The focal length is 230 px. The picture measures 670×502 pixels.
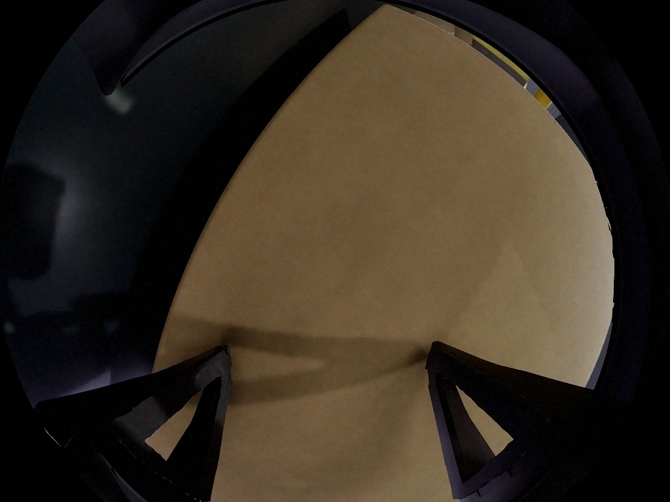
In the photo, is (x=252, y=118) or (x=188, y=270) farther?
(x=252, y=118)

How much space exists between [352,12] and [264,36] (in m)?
0.094

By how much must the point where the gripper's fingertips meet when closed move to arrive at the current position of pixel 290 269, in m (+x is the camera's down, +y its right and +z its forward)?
(-0.038, -0.015, 0.002)

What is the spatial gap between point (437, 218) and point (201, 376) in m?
0.112

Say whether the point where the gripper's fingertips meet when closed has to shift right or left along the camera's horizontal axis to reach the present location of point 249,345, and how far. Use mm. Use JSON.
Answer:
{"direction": "left", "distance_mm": 33}

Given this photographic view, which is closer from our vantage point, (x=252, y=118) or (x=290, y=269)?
(x=290, y=269)

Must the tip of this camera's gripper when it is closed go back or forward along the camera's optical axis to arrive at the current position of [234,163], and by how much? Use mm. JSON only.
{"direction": "forward", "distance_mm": 46}

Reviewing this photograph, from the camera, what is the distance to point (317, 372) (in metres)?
0.091

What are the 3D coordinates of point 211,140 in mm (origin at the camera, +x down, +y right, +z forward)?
(-62, -69, 109)

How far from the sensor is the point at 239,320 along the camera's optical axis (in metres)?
0.090

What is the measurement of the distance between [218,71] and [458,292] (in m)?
0.158

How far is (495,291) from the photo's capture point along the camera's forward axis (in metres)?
0.097

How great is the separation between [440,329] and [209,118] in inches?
6.12

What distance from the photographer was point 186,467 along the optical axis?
4.6cm

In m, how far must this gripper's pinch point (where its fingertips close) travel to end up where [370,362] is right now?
0.018

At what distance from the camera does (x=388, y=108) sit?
3.76 inches

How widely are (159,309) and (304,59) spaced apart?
206 mm

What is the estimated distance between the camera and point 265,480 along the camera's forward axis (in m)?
0.088

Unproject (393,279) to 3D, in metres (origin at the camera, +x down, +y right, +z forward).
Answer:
(0.012, 0.024, 0.094)

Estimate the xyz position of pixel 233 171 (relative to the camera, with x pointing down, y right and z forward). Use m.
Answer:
(-0.053, -0.067, 0.139)

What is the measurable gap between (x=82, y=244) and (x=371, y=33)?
19.2 cm

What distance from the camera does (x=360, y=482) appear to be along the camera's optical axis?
0.091 meters

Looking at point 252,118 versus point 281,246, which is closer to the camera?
point 281,246

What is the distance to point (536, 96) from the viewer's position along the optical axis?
575mm

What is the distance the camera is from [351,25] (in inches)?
5.04
